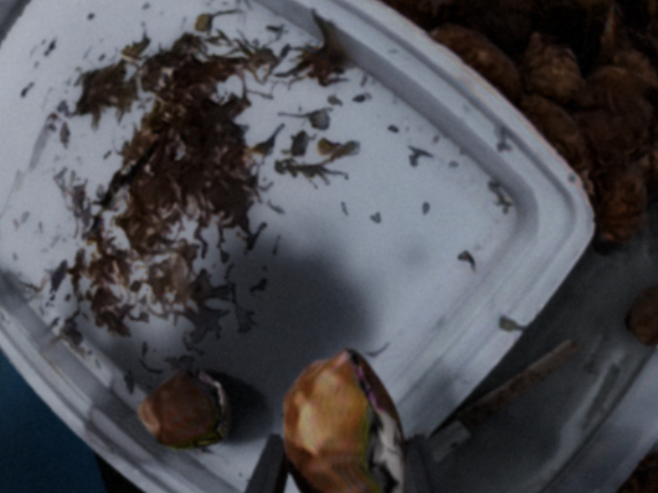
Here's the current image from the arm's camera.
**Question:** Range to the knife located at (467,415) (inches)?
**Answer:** Approximately 7.9 in.

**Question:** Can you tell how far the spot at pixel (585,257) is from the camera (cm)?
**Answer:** Approximately 19.5 cm.

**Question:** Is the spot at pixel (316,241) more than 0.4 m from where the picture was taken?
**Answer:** No.

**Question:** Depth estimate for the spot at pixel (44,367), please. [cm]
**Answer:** Approximately 17.8 cm.

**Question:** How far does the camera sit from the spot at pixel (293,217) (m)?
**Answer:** Approximately 0.189 m.

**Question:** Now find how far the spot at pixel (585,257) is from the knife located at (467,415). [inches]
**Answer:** Approximately 5.1 in.

